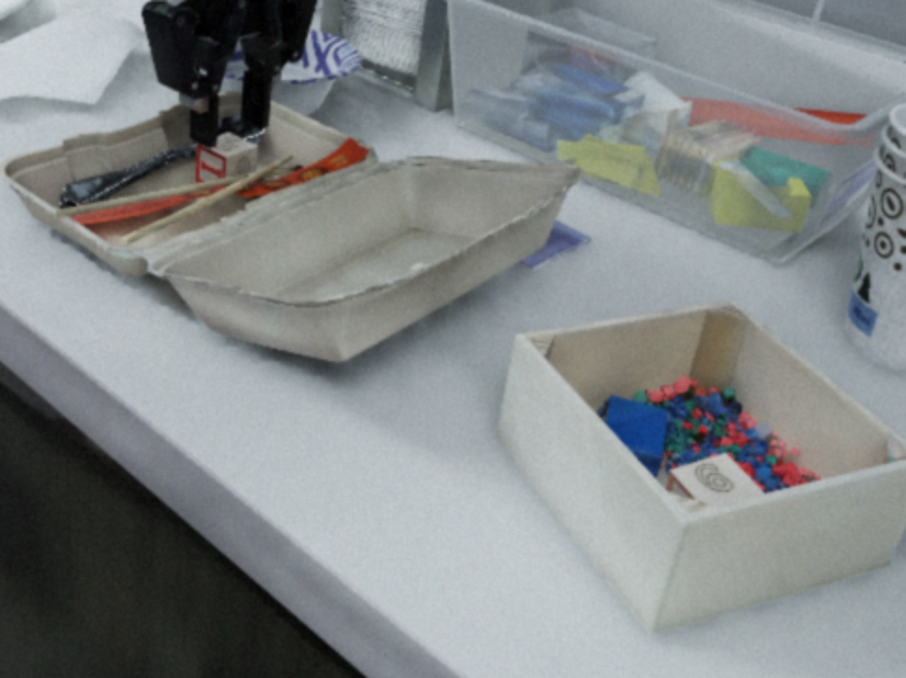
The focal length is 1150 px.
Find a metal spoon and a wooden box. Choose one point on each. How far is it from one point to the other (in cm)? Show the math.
Metal spoon: pixel (73, 192), depth: about 74.4 cm
Wooden box: pixel (864, 461), depth: about 52.1 cm
Offset in the image plane: about 42.4 cm
Depth offset = 74.4 - 52.1 = 22.3 cm
Distance = sqrt(offset in the image plane^2 + depth offset^2) = sqrt(42.4^2 + 22.3^2) = 47.9 cm
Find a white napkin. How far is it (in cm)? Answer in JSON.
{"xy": [54, 71], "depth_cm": 92.8}
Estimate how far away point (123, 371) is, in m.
0.605
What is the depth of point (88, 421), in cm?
61.5
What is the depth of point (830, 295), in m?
0.735
